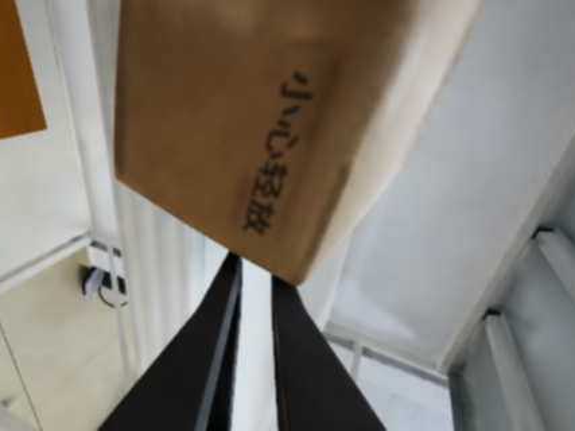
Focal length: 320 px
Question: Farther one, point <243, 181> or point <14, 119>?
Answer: point <14, 119>

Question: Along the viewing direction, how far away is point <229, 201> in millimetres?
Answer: 84

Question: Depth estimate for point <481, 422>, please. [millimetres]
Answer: 575

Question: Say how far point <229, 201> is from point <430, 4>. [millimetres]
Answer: 60

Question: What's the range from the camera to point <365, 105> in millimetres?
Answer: 65

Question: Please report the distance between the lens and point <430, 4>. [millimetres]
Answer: 62

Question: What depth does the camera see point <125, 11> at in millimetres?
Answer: 80

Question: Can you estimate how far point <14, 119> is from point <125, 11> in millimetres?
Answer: 364

